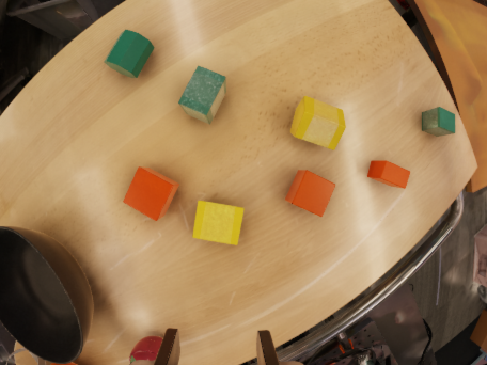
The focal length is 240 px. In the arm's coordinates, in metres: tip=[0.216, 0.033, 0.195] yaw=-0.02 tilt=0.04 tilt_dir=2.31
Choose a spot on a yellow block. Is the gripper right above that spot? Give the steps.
Yellow block: pixel (219, 220)
Spot straight below the gripper: (223, 269)
Offset right in the picture ≈ -0.002 m
Offset up in the picture ≈ 0.059 m
Picture right, in the arm's axes = (cos(yaw), sin(yaw)) = (cos(-0.02), sin(-0.02)) = (1.000, -0.020)
Picture up, in the arm's axes = (-sin(yaw), cos(yaw)) = (0.020, 1.000)
Move = offset right × picture right + offset up × picture up = -0.002 × (1.000, -0.020) + 0.059 × (0.020, 1.000) = (-0.001, 0.059) m
Goal = tip + move = (0.216, 0.033) + (-0.001, 0.059) = (0.215, 0.092) m
Distance to move = √((-0.001)² + 0.059²) = 0.059 m
Lined up (within 0.02 m)? 0.059 ≥ 0.02, so no
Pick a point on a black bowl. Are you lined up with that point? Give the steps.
Black bowl: pixel (40, 270)
Spot straight below the gripper: (223, 269)
Offset right in the picture ≈ -0.236 m
Offset up in the picture ≈ -0.029 m
Picture right, in the arm's axes = (cos(yaw), sin(yaw)) = (cos(-0.02), sin(-0.02)) = (1.000, -0.020)
Picture up, in the arm's axes = (-sin(yaw), cos(yaw)) = (0.020, 1.000)
Move = offset right × picture right + offset up × picture up = -0.236 × (1.000, -0.020) + (-0.029) × (0.020, 1.000) = (-0.237, -0.024) m
Goal = tip + move = (0.216, 0.033) + (-0.237, -0.024) = (-0.021, 0.009) m
Distance to move = √((-0.237)² + (-0.024)²) = 0.238 m
Lined up (within 0.02 m)? 0.238 ≥ 0.02, so no
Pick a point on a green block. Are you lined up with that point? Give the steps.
Green block: pixel (123, 59)
Spot straight below the gripper: (223, 269)
Offset right in the picture ≈ -0.091 m
Offset up in the picture ≈ 0.202 m
Picture right, in the arm's axes = (cos(yaw), sin(yaw)) = (cos(-0.02), sin(-0.02)) = (1.000, -0.020)
Picture up, in the arm's axes = (-sin(yaw), cos(yaw)) = (0.020, 1.000)
Move = offset right × picture right + offset up × picture up = -0.091 × (1.000, -0.020) + 0.202 × (0.020, 1.000) = (-0.087, 0.204) m
Goal = tip + move = (0.216, 0.033) + (-0.087, 0.204) = (0.129, 0.237) m
Distance to move = √((-0.087)² + 0.204²) = 0.222 m
Lined up (within 0.02 m)? 0.222 ≥ 0.02, so no
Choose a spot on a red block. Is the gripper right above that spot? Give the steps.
Red block: pixel (147, 189)
Spot straight below the gripper: (223, 269)
Offset right in the picture ≈ -0.065 m
Offset up in the picture ≈ 0.084 m
Picture right, in the arm's axes = (cos(yaw), sin(yaw)) = (cos(-0.02), sin(-0.02)) = (1.000, -0.020)
Picture up, in the arm's axes = (-sin(yaw), cos(yaw)) = (0.020, 1.000)
Move = offset right × picture right + offset up × picture up = -0.065 × (1.000, -0.020) + 0.084 × (0.020, 1.000) = (-0.063, 0.085) m
Goal = tip + move = (0.216, 0.033) + (-0.063, 0.085) = (0.153, 0.118) m
Distance to move = √((-0.063)² + 0.085²) = 0.106 m
Lined up (within 0.02 m)? 0.106 ≥ 0.02, so no
